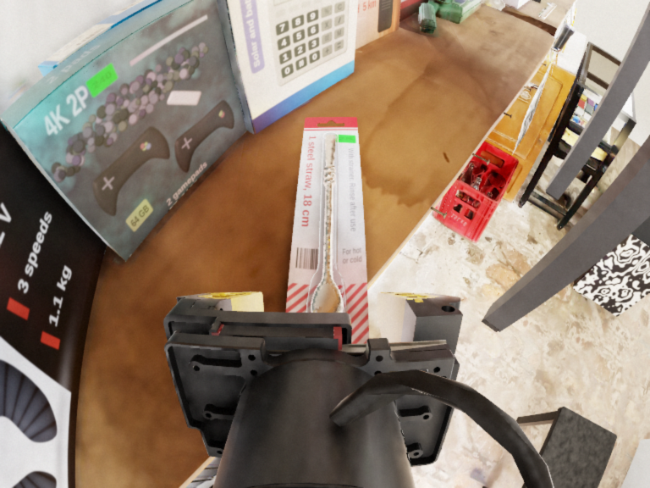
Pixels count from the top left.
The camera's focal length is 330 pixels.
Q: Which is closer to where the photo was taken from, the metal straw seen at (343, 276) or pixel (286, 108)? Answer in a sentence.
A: Measured from the camera, the closer of the metal straw seen at (343, 276) and pixel (286, 108) is the metal straw seen at (343, 276).
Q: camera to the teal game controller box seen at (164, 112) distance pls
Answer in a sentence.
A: The image puts the teal game controller box seen at (164, 112) at a depth of 8.5 inches.
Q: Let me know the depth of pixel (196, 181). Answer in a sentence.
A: Pixel (196, 181) appears at a camera distance of 11.3 inches.
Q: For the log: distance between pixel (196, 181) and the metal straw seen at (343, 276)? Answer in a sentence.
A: The real-world distance between pixel (196, 181) and the metal straw seen at (343, 276) is approximately 6.4 inches.
